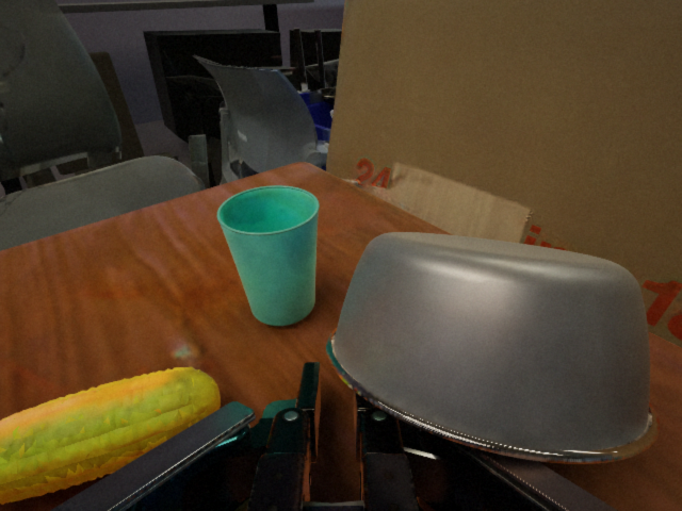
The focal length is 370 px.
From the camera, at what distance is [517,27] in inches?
9.46

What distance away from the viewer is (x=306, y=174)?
38.1 centimetres

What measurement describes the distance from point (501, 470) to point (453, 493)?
2.8 centimetres

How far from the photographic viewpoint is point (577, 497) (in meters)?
0.082

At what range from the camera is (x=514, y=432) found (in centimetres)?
9.5

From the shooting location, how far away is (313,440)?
0.420 feet

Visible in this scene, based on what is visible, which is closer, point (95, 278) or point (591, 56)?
point (591, 56)

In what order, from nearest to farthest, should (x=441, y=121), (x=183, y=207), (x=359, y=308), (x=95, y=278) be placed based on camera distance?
(x=359, y=308) < (x=95, y=278) < (x=441, y=121) < (x=183, y=207)

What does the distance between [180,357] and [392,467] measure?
0.140m

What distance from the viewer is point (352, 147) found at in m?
0.376

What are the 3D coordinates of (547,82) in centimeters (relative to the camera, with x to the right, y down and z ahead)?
(13.2, -11.1, 23.5)

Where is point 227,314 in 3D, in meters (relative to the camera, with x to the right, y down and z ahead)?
(-0.067, 0.035, 0.217)

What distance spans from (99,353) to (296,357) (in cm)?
10.5

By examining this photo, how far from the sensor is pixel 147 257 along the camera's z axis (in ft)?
0.873

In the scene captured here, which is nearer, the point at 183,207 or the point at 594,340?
the point at 594,340

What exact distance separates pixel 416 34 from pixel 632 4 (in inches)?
5.66

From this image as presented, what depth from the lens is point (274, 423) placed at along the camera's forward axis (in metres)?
0.115
